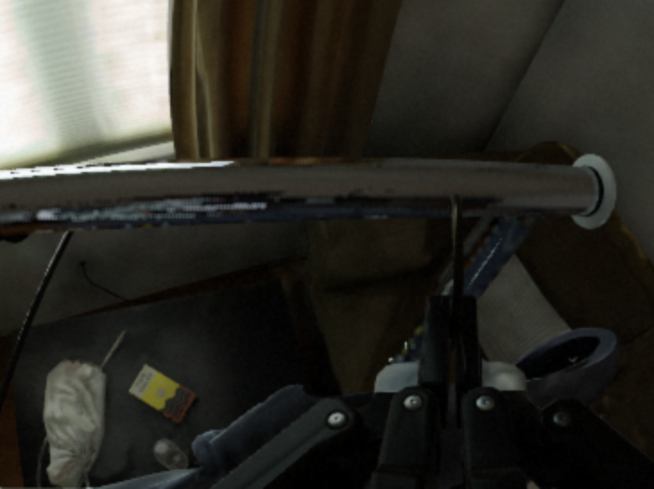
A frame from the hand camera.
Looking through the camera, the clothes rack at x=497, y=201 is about 19.2 cm away.
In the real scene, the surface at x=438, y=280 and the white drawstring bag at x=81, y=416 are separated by 119.6 cm, point to point.
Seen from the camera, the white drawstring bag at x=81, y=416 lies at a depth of 117.2 cm.
